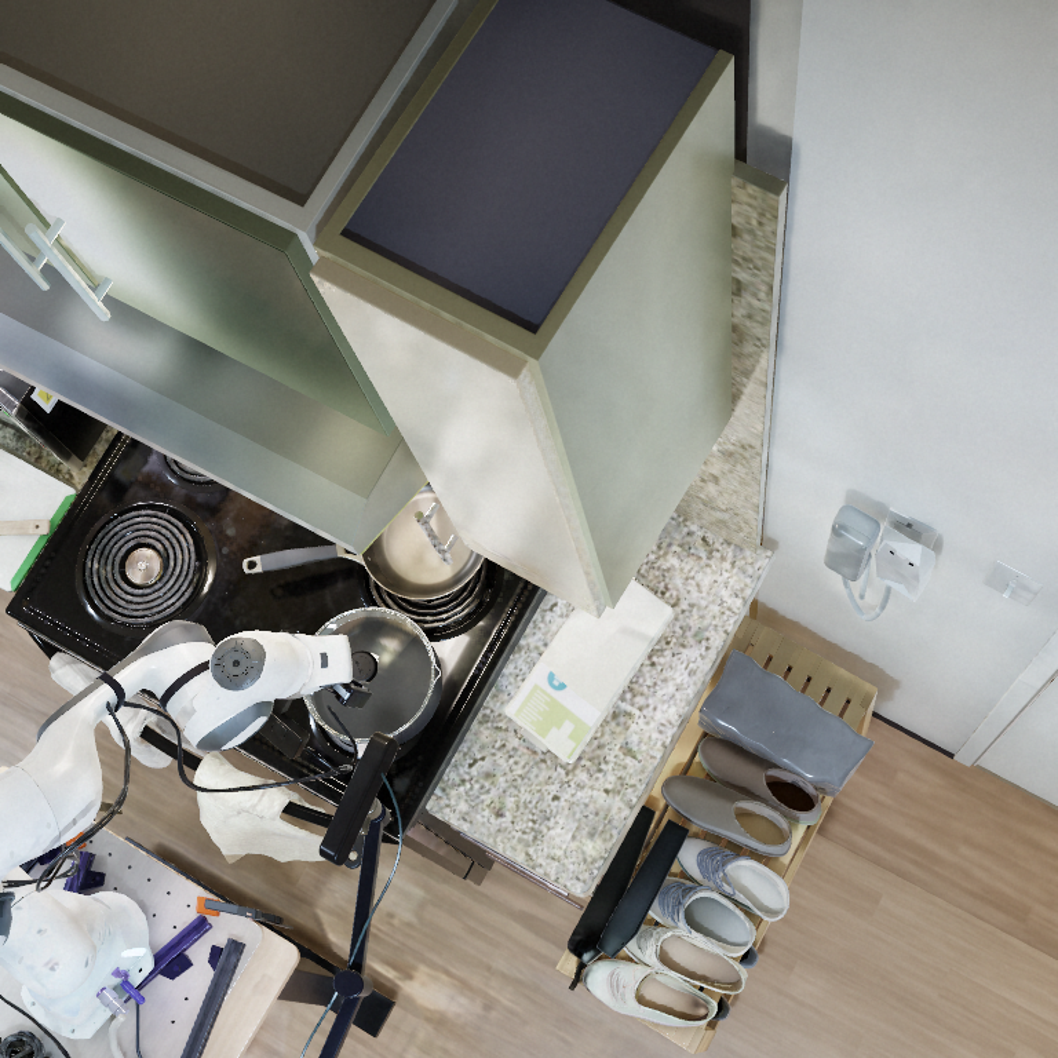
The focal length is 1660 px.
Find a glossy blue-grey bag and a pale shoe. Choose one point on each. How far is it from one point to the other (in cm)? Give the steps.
Glossy blue-grey bag: at (790, 741), depth ≈ 279.2 cm
Pale shoe: at (660, 1007), depth ≈ 282.1 cm
Difference in the image plane ≈ 50.5 cm
Depth difference = 282.1 − 279.2 = 2.9 cm
Total distance = √(difference in the image plane² + depth difference²) = √(50.5² + 2.9²) = 50.6 cm
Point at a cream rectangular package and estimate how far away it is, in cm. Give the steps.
Pixel: (582, 703)
Edges: (534, 743), (643, 585)
Apparent size = √((643 − 534)² + (743 − 585)²) = 192 px
Actual size ≈ 29.7 cm
Distance = focal length × actual size ÷ apparent size = 1660 × 29.7 ÷ 192 = 256.8 cm
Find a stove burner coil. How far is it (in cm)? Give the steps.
Pixel: (143, 569)
Edges: (89, 591), (193, 542)
Apparent size = √((193 − 89)² + (591 − 542)²) = 115 px
Actual size ≈ 18.5 cm
Distance = focal length × actual size ÷ apparent size = 1660 × 18.5 ÷ 115 = 267.0 cm
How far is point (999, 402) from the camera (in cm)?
178.0
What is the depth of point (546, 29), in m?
1.350
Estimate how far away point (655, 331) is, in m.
1.542
